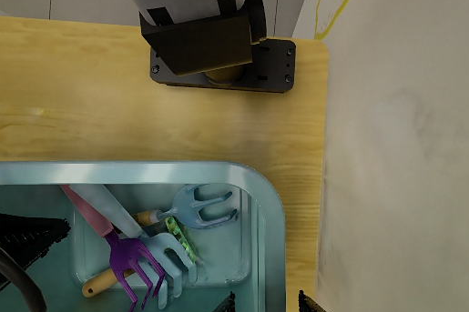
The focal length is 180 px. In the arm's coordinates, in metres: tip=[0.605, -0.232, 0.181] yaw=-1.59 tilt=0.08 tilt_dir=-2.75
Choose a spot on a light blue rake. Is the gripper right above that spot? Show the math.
Light blue rake: pixel (86, 192)
Spot straight below the gripper: (261, 215)
Error right in the picture ≈ -0.212 m
Error up in the picture ≈ 0.055 m
Picture right, in the arm's axes = (cos(yaw), sin(yaw)) = (cos(-1.59), sin(-1.59)) = (-0.019, -1.000)
Picture up, in the arm's axes = (-sin(yaw), cos(yaw)) = (1.000, -0.019)
Move = error right × picture right + error up × picture up = -0.212 × (-0.019, -1.000) + 0.055 × (1.000, -0.019) = (0.059, 0.211) m
Goal = tip + move = (0.605, -0.232) + (0.059, 0.211) = (0.664, -0.021) m
Length of the move = √(0.059² + 0.211²) = 0.219 m
Lined up (within 0.02 m)? 0.219 ≥ 0.02, so no
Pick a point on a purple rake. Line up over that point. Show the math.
Purple rake: pixel (129, 255)
Spot straight below the gripper: (261, 215)
Error right in the picture ≈ -0.176 m
Error up in the picture ≈ -0.035 m
Picture right, in the arm's axes = (cos(yaw), sin(yaw)) = (cos(-1.59), sin(-1.59)) = (-0.019, -1.000)
Picture up, in the arm's axes = (-sin(yaw), cos(yaw)) = (1.000, -0.019)
Move = error right × picture right + error up × picture up = -0.176 × (-0.019, -1.000) + (-0.035) × (1.000, -0.019) = (-0.032, 0.177) m
Goal = tip + move = (0.605, -0.232) + (-0.032, 0.177) = (0.573, -0.055) m
Length of the move = √((-0.032)² + 0.177²) = 0.180 m
Lined up already (within 0.02 m)? 0.180 ≥ 0.02, so no
